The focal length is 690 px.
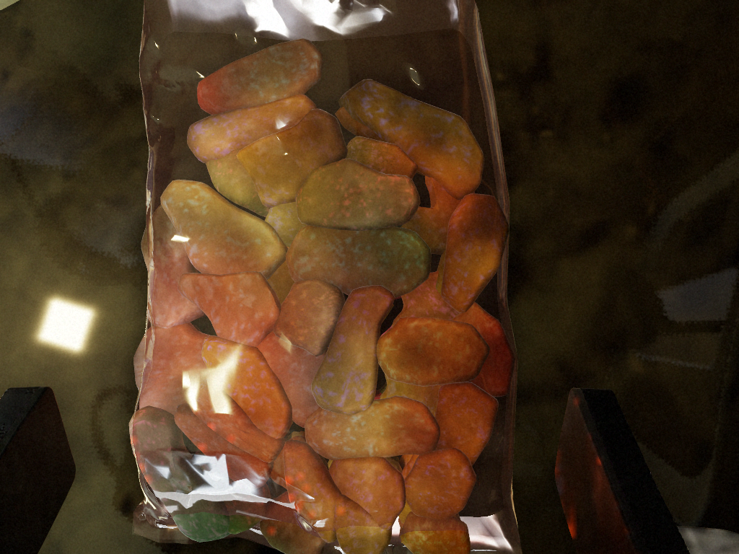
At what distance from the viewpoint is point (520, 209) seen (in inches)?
6.29

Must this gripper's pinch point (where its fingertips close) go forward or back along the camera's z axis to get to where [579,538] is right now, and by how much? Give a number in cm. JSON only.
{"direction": "back", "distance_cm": 2.2}

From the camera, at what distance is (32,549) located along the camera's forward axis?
10.8cm

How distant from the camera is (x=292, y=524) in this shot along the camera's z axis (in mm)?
143

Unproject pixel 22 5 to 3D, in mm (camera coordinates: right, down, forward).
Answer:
(-83, -65, 165)

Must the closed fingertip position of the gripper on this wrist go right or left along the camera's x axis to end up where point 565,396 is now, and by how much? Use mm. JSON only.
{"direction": "right", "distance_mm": 54}

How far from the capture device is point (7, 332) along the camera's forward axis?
6.27 inches

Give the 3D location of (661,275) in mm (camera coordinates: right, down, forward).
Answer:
(66, 0, 158)

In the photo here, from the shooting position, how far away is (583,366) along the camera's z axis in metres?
0.157

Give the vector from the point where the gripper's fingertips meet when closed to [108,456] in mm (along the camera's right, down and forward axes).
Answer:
(-49, 22, 26)

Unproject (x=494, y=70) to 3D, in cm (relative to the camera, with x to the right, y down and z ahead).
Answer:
(2.9, -4.8, 16.2)

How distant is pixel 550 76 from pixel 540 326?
5.8 centimetres

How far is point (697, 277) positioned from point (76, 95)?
0.492ft

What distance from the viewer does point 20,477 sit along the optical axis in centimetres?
10.5

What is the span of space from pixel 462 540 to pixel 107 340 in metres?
0.089

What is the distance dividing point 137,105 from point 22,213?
3.7cm

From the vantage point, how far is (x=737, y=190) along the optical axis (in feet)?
0.523

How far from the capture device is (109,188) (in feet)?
0.530

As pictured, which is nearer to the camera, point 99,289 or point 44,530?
point 44,530

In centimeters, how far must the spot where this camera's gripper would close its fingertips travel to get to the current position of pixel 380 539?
3.7

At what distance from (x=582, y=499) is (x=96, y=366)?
0.358ft

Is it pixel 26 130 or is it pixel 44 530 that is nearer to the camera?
pixel 44 530

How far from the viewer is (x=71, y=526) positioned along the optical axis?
0.156m
